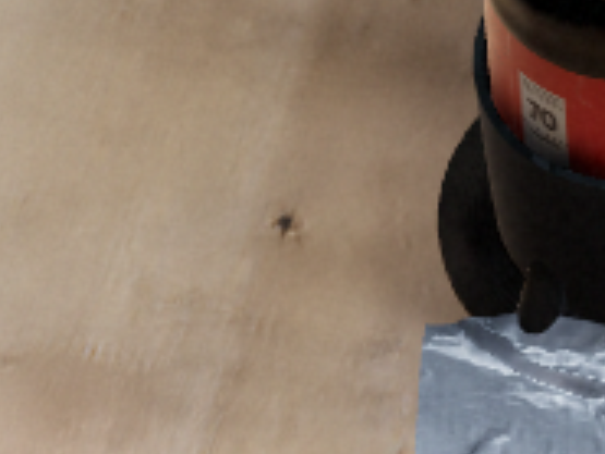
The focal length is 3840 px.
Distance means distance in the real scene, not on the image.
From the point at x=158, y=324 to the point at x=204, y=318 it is 0.4 inches.
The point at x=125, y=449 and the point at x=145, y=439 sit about 0.2 inches from each other.
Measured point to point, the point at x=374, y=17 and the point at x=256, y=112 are 1.6 inches apart.
